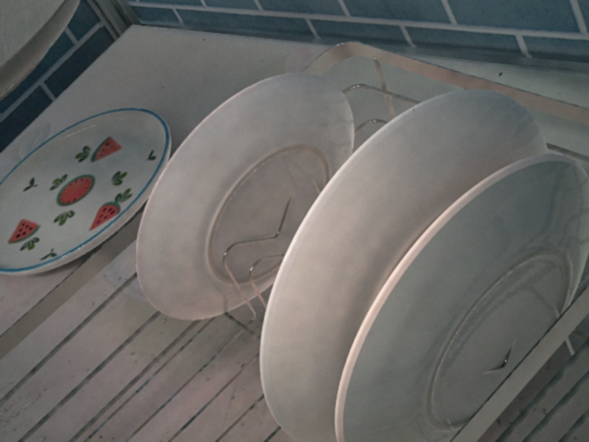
<question>Find the depth of the metal wire dish rack located at (548, 343).</question>
<answer>18 inches</answer>
<question>Point (30, 139) and the white plate located at (40, 223): which of them is farther from the lens?</question>
<answer>point (30, 139)</answer>
<question>Point (30, 29) vs point (391, 395): is the first one farther from the camera? Yes or no?</question>
<answer>yes</answer>
